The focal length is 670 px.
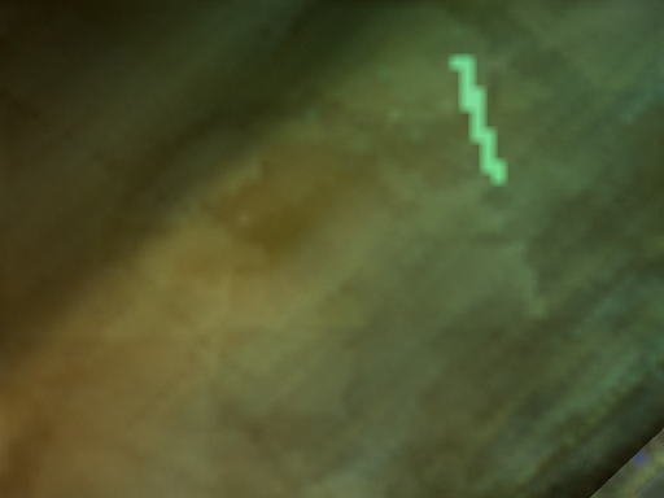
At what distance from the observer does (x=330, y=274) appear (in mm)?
29

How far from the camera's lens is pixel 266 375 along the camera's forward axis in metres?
0.028

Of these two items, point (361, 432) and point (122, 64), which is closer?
point (361, 432)

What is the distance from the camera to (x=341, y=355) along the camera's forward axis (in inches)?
1.05

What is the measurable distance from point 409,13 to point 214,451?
26mm

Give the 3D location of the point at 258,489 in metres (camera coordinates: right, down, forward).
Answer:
(-0.003, 0.009, 0.025)

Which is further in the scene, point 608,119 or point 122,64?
point 122,64

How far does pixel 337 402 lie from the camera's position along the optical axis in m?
0.025

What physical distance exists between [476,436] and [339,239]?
0.011 meters

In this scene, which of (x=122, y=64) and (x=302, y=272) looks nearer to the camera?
(x=302, y=272)

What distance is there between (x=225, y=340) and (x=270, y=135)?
0.042ft

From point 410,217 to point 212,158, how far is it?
0.048ft

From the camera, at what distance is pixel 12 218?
46mm

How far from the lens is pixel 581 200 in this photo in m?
0.025

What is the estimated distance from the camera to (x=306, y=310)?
0.029 m

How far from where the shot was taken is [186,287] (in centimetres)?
3.3

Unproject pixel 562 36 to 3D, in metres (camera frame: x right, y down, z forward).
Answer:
(0.011, -0.010, 0.031)

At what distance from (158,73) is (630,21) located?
0.031 metres

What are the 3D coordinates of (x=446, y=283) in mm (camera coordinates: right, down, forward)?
(5, 1, 26)

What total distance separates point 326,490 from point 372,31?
0.026m

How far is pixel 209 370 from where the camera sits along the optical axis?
29mm
